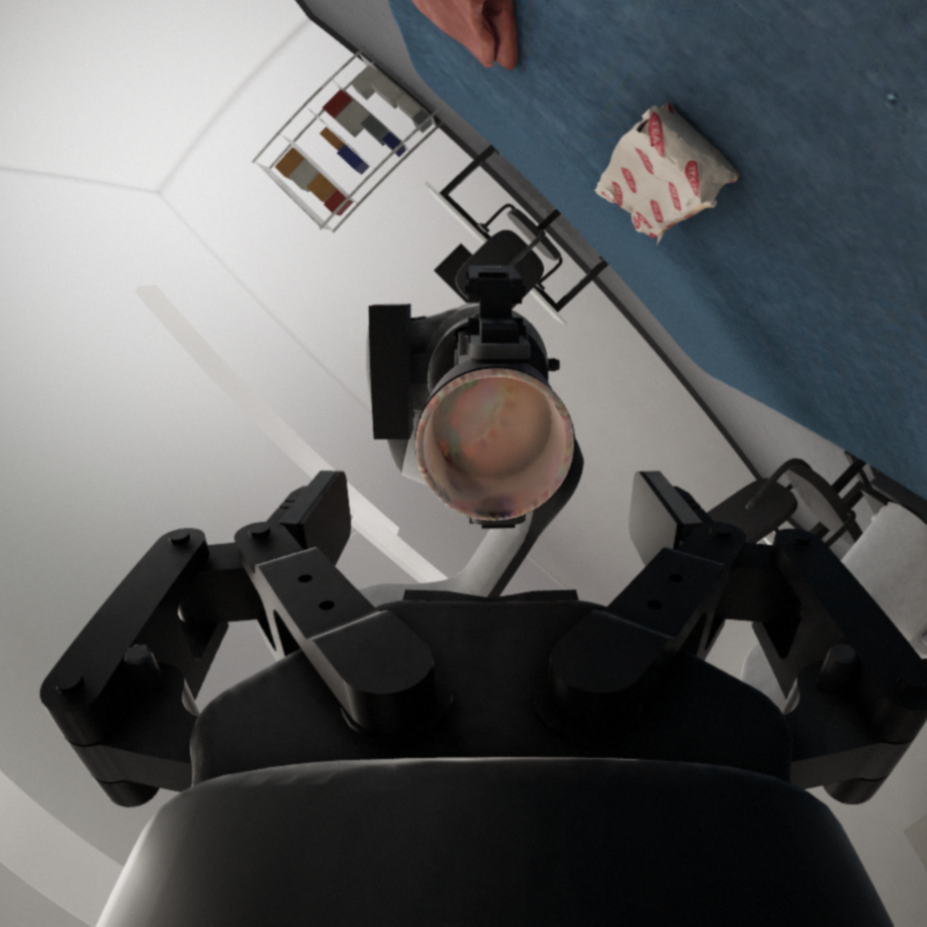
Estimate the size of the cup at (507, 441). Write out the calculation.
Real size ≈ 5.7 cm
Opposite edges: (415, 435), (574, 446)
Apparent size = √((574 − 415)² + (446 − 435)²) = 159 px
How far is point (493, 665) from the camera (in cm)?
6.7
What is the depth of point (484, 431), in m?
0.215
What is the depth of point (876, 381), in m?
0.289
